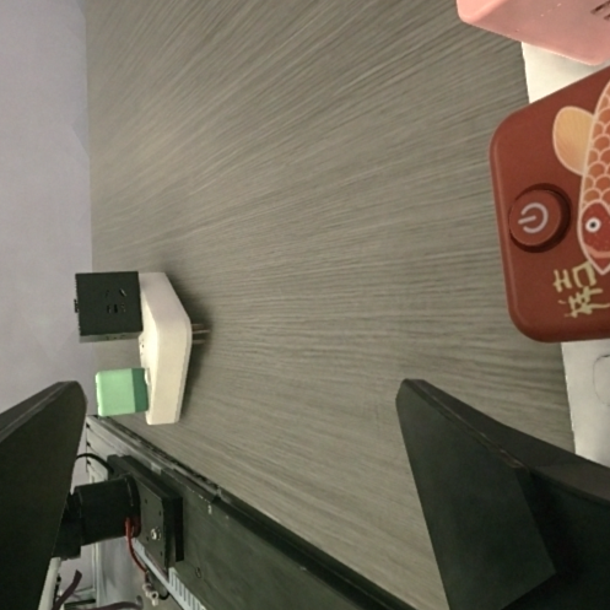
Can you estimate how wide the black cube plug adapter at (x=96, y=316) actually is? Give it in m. 0.061 m
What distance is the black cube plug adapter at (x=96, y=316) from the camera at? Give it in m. I'd say 0.501 m.
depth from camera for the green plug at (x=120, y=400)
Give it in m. About 0.502 m from the camera.
